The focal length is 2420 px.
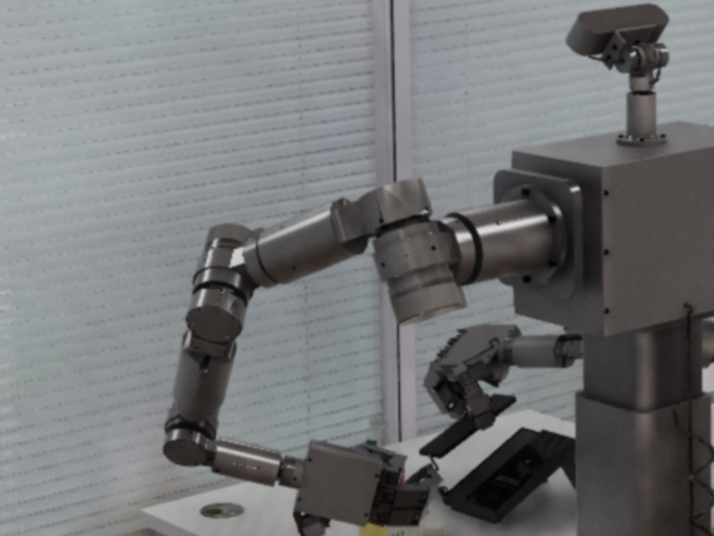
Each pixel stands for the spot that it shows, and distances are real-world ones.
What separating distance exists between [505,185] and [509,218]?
10.9 cm

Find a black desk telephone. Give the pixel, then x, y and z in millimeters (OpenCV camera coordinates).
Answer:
(482, 498), at (190, 347, 3661)

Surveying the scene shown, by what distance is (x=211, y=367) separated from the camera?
124.47 inches

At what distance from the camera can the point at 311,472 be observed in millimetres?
3293

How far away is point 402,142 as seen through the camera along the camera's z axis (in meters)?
3.959

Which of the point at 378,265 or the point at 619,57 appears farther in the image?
the point at 619,57

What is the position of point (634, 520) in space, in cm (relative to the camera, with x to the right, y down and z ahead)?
(37.3, 33.9, 325.4)

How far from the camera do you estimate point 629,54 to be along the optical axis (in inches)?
124.74

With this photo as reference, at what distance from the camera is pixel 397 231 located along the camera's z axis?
2973mm

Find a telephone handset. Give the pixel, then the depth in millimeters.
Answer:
(436,447), 3729 millimeters

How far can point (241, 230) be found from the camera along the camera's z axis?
318.4 centimetres

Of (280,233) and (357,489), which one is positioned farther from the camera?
(357,489)

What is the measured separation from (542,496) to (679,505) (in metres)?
0.506

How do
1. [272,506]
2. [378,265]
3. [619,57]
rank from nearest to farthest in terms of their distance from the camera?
[378,265], [619,57], [272,506]

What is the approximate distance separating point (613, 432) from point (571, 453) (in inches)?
18.06

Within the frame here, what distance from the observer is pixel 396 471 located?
10.812 ft

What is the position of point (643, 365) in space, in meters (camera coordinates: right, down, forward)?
(0.380, 0.129, 3.212)

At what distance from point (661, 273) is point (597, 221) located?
0.134 meters

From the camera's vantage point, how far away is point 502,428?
13.539 ft
